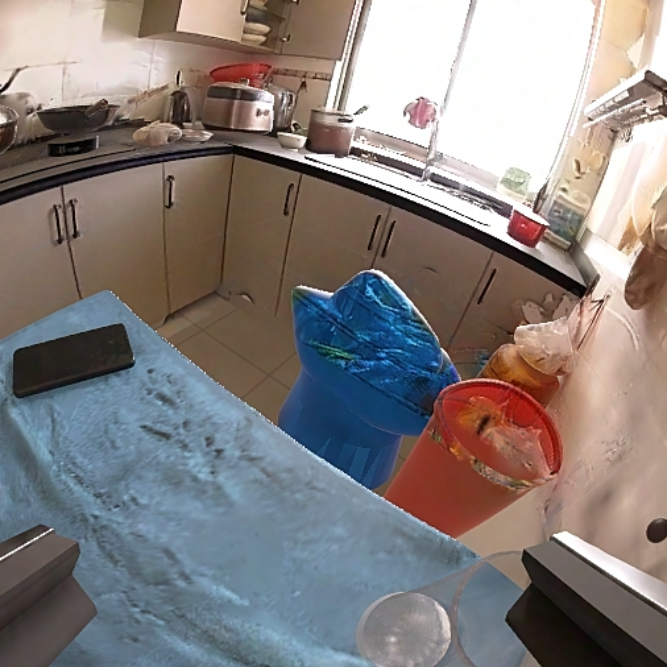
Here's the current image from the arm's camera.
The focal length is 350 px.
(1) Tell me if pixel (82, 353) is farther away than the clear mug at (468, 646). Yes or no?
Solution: Yes
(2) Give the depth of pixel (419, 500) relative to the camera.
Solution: 623 mm
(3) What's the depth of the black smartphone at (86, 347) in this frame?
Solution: 353 mm
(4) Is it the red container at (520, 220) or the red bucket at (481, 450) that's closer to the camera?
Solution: The red bucket
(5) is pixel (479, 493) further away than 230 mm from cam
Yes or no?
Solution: Yes
